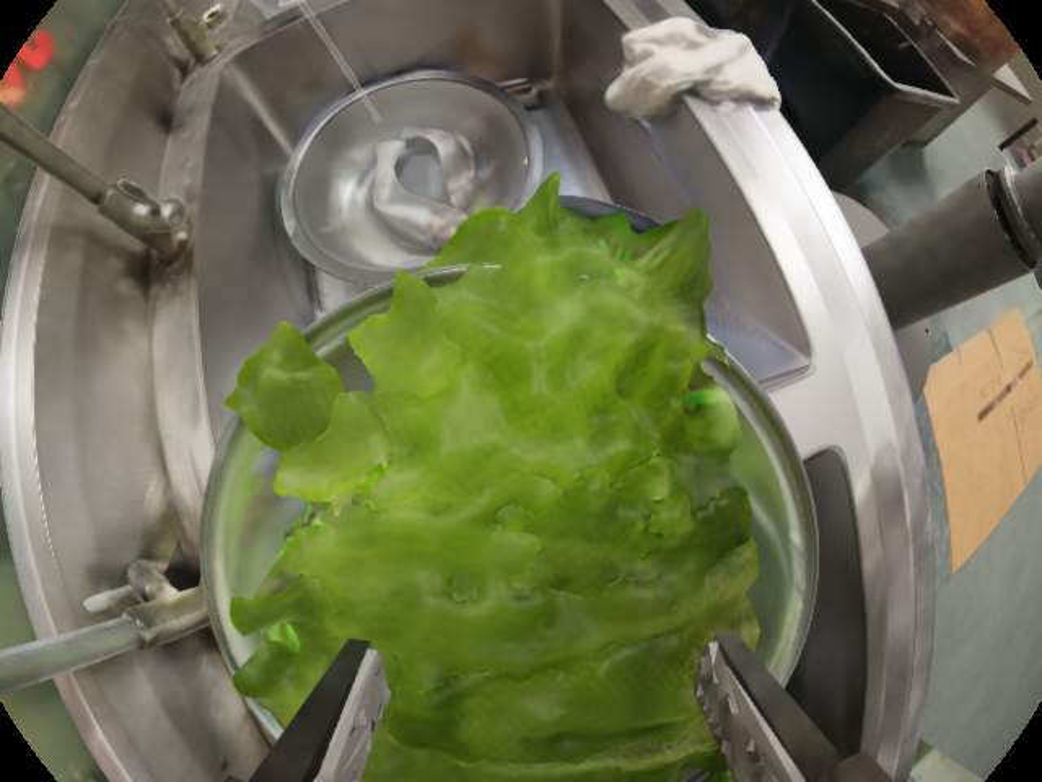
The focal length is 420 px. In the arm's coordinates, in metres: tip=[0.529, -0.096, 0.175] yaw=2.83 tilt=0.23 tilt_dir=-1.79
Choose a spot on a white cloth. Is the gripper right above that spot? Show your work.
White cloth: pixel (709, 74)
Going straight down, the gripper lands at: (538, 570)
Error right in the image ≈ 0.140 m
Error up in the image ≈ 0.322 m
Image right, in the arm's axes = (cos(yaw), sin(yaw)) = (cos(2.83), sin(2.83)) = (-0.952, 0.307)
Image up, in the arm's axes = (-sin(yaw), cos(yaw)) = (-0.307, -0.952)
Move = error right × image right + error up × image up = 0.140 × (-0.952, 0.307) + 0.322 × (-0.307, -0.952) = (-0.232, -0.264) m
New position = tip + move = (0.529, -0.096) + (-0.232, -0.264) = (0.297, -0.360) m
Distance to move = √((-0.232)² + (-0.264)²) = 0.351 m
Lined up (within 0.02 m)? 0.351 ≥ 0.02, so no
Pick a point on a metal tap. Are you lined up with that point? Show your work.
Metal tap: pixel (116, 634)
Going straight down, the gripper lands at: (538, 570)
Error right in the image ≈ -0.204 m
Error up in the image ≈ -0.058 m
Image right, in the arm's axes = (cos(yaw), sin(yaw)) = (cos(2.83), sin(2.83)) = (-0.952, 0.307)
Image up, in the arm's axes = (-sin(yaw), cos(yaw)) = (-0.307, -0.952)
Move = error right × image right + error up × image up = -0.204 × (-0.952, 0.307) + (-0.058) × (-0.307, -0.952) = (0.212, -0.007) m
New position = tip + move = (0.529, -0.096) + (0.212, -0.007) = (0.741, -0.103) m
Distance to move = √(0.212² + (-0.007)²) = 0.212 m
Lined up (within 0.02 m)? 0.212 ≥ 0.02, so no
